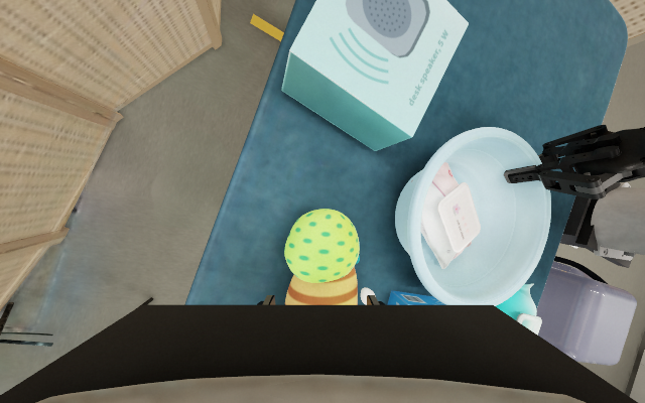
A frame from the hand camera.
The distance between the lens and the plush toy at (307, 246) is 9.3 in.
In terms of distance to the camera, between the spot at pixel (371, 213) and the green speaker box at (352, 47) the larger belongs to the spot at pixel (371, 213).
The spot at pixel (2, 5) is at a depth of 15.5 in.
Along the camera's viewing axis, the spot at pixel (104, 85) is 26.6 in out.
How much farther the spot at pixel (127, 20) is than the spot at pixel (354, 30) from the camera: 13.9 in.
Of the two, the spot at pixel (485, 31) and the spot at pixel (223, 284), the farther is the spot at pixel (485, 31).
